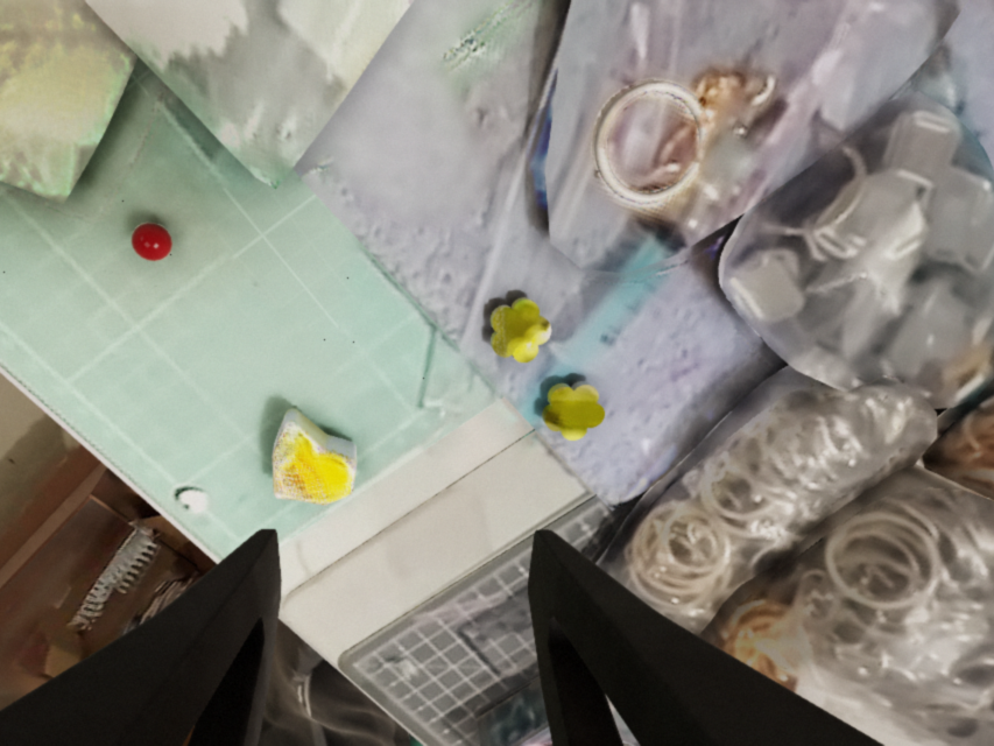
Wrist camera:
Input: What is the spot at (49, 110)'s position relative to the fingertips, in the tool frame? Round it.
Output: 9 cm to the left, 7 cm up, 8 cm forward
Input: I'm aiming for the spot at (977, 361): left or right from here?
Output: Right
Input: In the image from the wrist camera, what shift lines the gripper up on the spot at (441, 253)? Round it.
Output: 1 cm to the right, 3 cm up
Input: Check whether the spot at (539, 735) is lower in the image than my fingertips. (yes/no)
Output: Yes
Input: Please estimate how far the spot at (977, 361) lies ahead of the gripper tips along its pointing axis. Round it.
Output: About 10 cm
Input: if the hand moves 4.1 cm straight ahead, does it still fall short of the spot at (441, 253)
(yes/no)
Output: Yes
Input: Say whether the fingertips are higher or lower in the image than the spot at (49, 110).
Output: Lower
